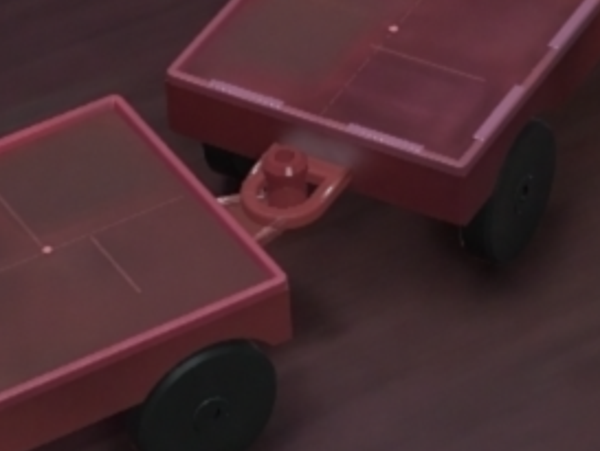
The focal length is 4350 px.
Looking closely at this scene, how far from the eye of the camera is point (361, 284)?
95.5 cm

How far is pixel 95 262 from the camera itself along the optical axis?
0.898 m

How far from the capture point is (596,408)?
92.2cm

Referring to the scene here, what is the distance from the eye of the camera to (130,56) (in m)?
1.021

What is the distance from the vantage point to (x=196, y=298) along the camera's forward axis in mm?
888

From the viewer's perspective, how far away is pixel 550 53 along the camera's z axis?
0.943m

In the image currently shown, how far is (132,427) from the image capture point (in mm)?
895

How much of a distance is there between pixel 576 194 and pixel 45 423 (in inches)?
6.25

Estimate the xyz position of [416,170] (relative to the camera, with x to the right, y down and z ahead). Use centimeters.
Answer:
(2.5, -1.2, 92.2)

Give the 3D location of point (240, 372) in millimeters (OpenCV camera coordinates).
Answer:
(-12, 30, 897)

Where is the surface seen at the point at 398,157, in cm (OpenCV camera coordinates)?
(2.1, -1.4, 92.2)

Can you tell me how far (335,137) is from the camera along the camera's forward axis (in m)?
0.928

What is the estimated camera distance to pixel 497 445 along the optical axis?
0.914 metres
